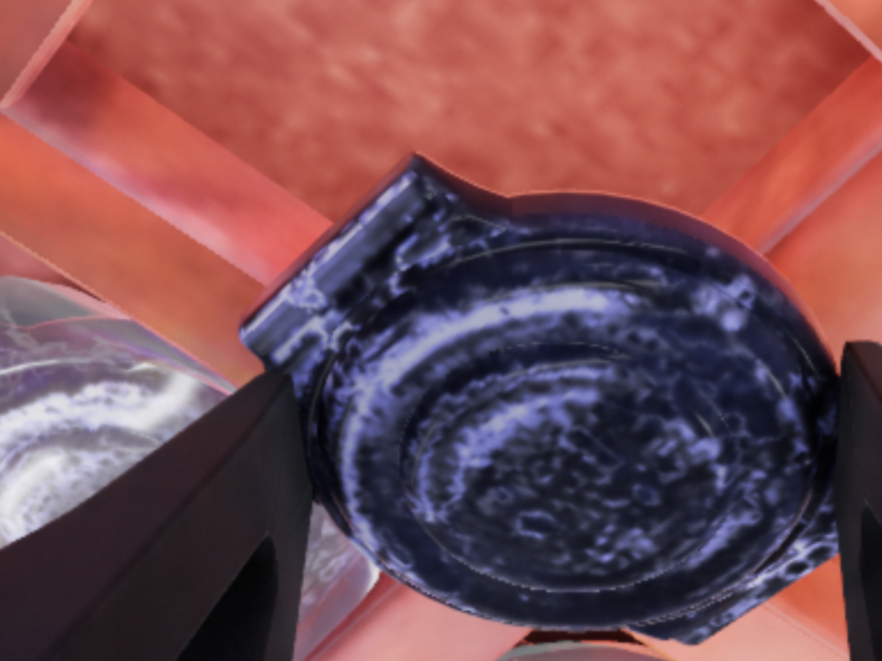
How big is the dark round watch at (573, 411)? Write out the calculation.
Actual size ≈ 5.1 cm
Opposite edges: (244, 343), (835, 465)
Apparent size = √((835 - 244)² + (465 - 343)²) = 603 px
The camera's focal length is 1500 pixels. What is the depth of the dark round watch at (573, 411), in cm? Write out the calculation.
Depth = focal length · actual size / apparent size = 1500 · 5.1 / 603 = 12.7 cm
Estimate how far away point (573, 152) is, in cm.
15.7
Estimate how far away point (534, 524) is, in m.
0.129
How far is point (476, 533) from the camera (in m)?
0.130
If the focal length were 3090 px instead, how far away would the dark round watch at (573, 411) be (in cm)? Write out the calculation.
Depth = focal length · actual size / apparent size = 3090 · 5.1 / 603 = 26.1 cm
